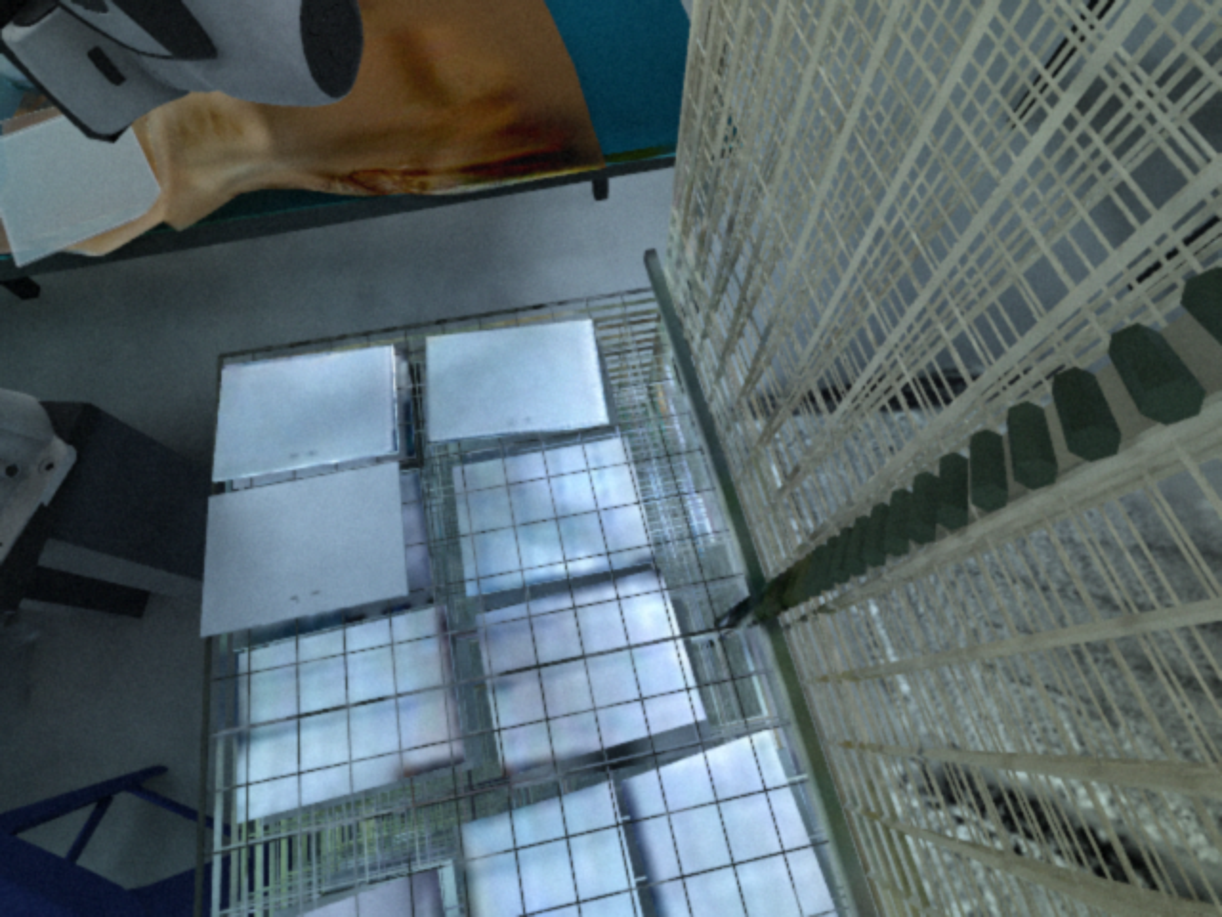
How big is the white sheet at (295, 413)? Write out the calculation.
Actual size ≈ 23.5 cm
Edge pixels: (217, 423), (396, 401)
Apparent size = √((396 − 217)² + (423 − 401)²) = 180 px
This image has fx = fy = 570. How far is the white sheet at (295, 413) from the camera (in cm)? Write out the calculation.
Distance = focal length × actual size ÷ apparent size = 570 × 23.5 ÷ 180 = 74.4 cm
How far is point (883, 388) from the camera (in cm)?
38.3
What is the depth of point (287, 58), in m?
0.34
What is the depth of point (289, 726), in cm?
64.3
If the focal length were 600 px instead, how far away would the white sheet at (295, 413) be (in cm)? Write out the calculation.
Distance = focal length × actual size ÷ apparent size = 600 × 23.5 ÷ 180 = 78.3 cm
